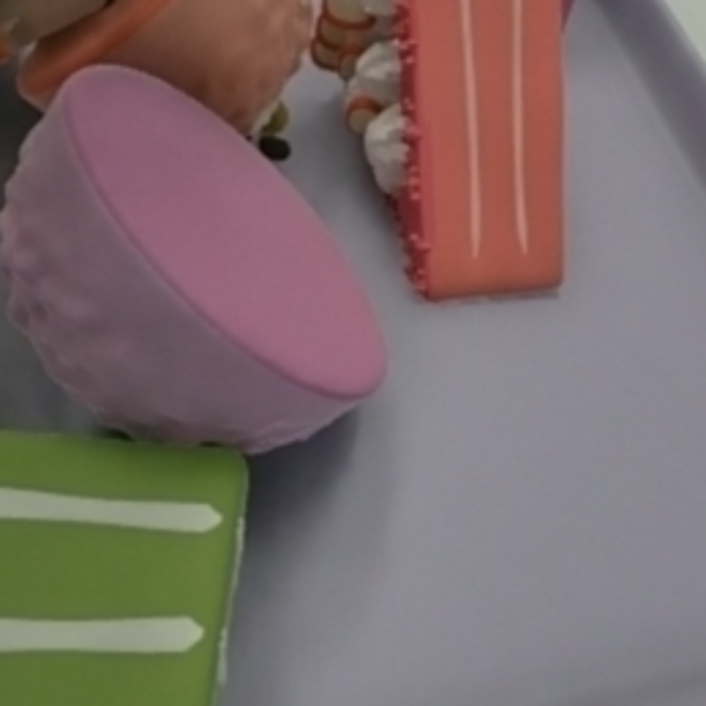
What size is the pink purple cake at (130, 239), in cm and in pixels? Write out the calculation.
Physical size ≈ 4.7 cm
Opposite edges: (27, 136), (318, 427)
Apparent size = √((318 - 27)² + (427 - 136)²) = 412 px
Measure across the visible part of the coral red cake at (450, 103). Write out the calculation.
Physical size ≈ 4.4 cm
Opposite edges: (346, 103), (564, 103)
Apparent size = 564 - 346 = 218 px
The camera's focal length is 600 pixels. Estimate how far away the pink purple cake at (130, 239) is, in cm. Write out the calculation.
Depth = focal length · physical size / apparent size = 600 · 4.7 / 412 = 6.8 cm
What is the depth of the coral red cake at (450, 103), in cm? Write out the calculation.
Depth = focal length · physical size / apparent size = 600 · 4.4 / 218 = 12.1 cm
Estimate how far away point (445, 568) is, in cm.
9.9
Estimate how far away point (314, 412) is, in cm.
7.6
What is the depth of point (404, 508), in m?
0.103
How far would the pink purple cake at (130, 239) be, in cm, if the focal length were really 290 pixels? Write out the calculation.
Depth = focal length · physical size / apparent size = 290 · 4.7 / 412 = 3.3 cm
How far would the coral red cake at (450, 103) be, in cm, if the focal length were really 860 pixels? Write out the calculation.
Depth = focal length · physical size / apparent size = 860 · 4.4 / 218 = 17.4 cm
